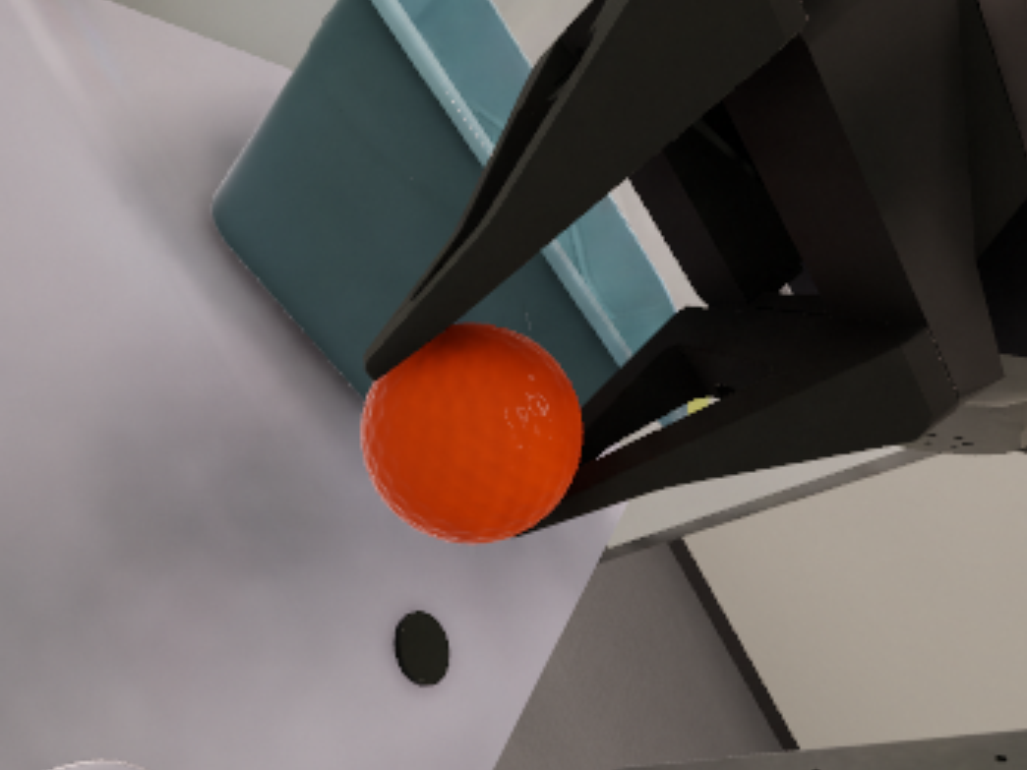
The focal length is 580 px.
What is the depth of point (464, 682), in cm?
40.0
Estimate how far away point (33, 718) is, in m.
0.219
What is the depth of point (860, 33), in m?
0.076
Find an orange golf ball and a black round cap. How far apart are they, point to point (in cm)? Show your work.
Orange golf ball: at (464, 420), depth ≈ 9.5 cm
Black round cap: at (411, 644), depth ≈ 36.9 cm
Offset in the image plane ≈ 12.1 cm
Depth offset = 36.9 − 9.5 = 27.4 cm
Straight-line distance = √(offset in the image plane² + depth offset²) = √(12.1² + 27.4²) = 30.0 cm
